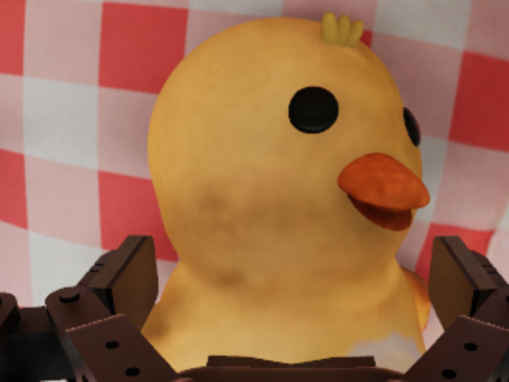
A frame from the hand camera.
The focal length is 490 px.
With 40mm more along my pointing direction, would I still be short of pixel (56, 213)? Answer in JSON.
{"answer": true}
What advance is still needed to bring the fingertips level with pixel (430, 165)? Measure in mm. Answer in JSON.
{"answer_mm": 75}
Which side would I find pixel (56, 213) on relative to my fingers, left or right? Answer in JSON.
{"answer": "left"}
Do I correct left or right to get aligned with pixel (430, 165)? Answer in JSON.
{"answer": "right"}
